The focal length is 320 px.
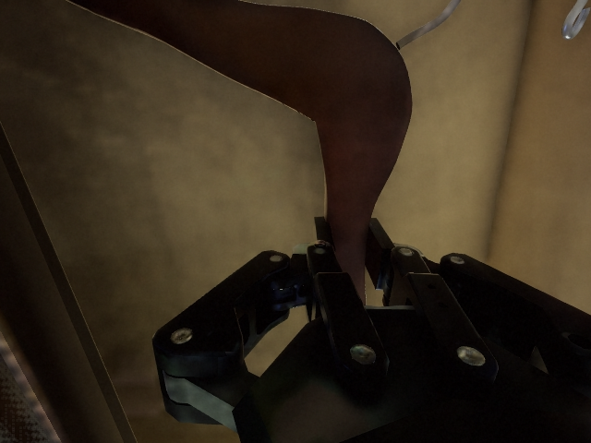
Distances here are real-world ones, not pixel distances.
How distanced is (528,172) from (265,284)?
18.5 cm

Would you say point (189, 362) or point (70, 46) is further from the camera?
point (70, 46)

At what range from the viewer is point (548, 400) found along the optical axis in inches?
2.86

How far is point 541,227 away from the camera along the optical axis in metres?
0.19

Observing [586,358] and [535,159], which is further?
[535,159]

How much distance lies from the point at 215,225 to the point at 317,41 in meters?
0.12

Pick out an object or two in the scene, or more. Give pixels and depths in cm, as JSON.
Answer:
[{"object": "hanger", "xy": [279, 65], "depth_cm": 13.1}]

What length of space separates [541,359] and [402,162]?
0.14 m

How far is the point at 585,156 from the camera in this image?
6.39 inches

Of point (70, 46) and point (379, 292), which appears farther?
point (379, 292)

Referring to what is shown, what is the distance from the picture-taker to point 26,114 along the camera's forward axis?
0.537 ft

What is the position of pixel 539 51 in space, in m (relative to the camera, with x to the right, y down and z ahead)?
(0.138, -0.096, 0.180)

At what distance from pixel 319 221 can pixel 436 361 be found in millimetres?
93

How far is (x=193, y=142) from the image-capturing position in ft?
0.59

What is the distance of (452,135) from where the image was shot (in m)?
0.20

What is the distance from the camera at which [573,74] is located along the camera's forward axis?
0.534 feet

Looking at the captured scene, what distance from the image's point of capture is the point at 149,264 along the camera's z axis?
20.6 centimetres

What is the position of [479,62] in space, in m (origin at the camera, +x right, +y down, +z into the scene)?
(0.109, -0.094, 0.189)
